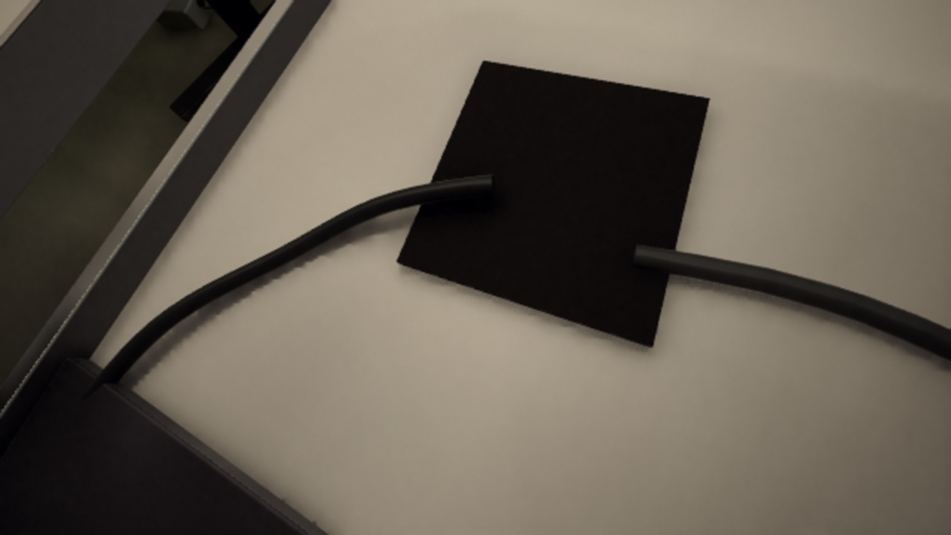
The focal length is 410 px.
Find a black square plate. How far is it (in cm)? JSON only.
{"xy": [544, 143], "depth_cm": 12.6}
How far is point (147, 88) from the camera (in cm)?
133.7
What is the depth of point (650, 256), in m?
0.11
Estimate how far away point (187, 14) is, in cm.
130.7
